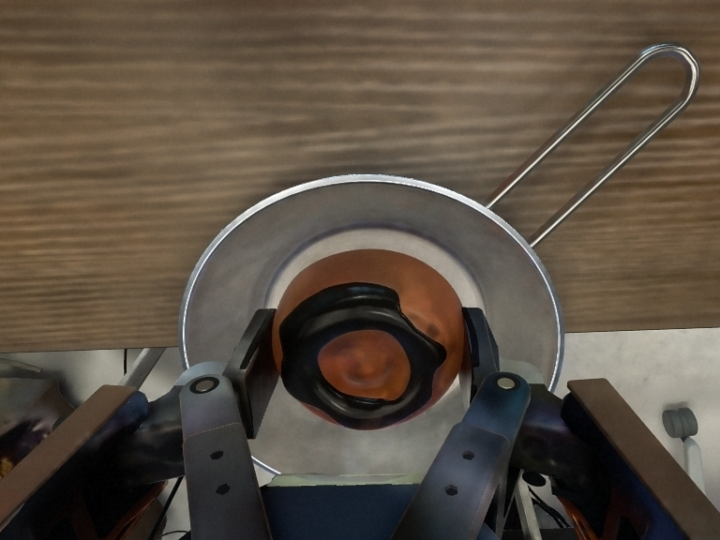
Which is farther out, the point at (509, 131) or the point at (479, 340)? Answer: The point at (509, 131)
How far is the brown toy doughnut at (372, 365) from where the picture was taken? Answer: 6.3 inches
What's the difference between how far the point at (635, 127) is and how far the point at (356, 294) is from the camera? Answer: 0.9 inches
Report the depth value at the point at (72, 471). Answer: 4.2 inches
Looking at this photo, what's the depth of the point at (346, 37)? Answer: 6.4 inches
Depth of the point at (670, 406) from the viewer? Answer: 41.7 inches
